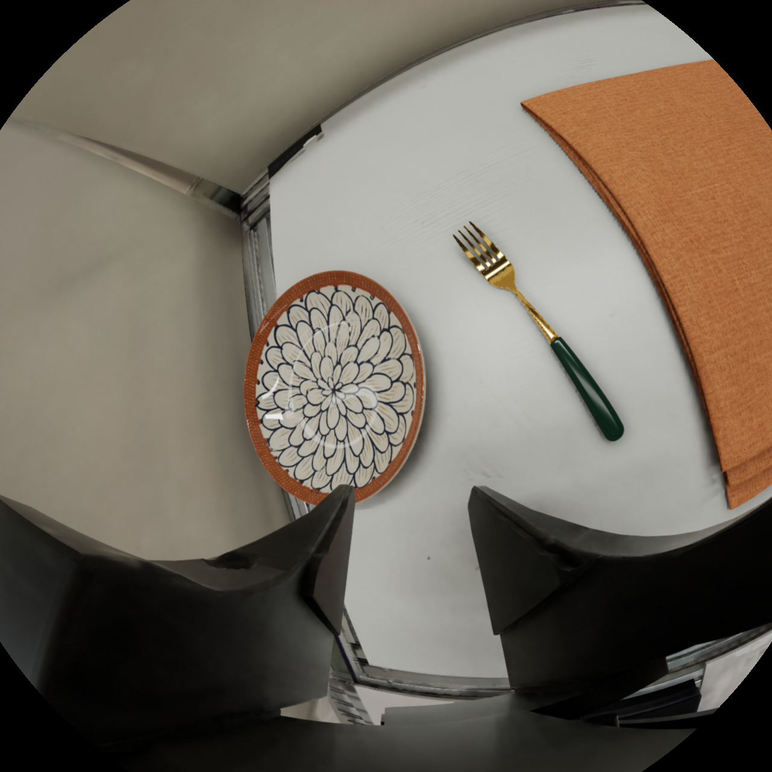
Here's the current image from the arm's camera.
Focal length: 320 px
TCP lateral offset to the gold fork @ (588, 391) (cm; count right as positive): 12.3
the white patterned plate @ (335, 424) sideways distance from gripper (cm; use signs: + is right): -5.7
distance from camera to the gold fork (cm): 18.2
pixel (459, 532) lateral side vs the fingertips: right
fingertip approach distance the white patterned plate (cm): 13.6
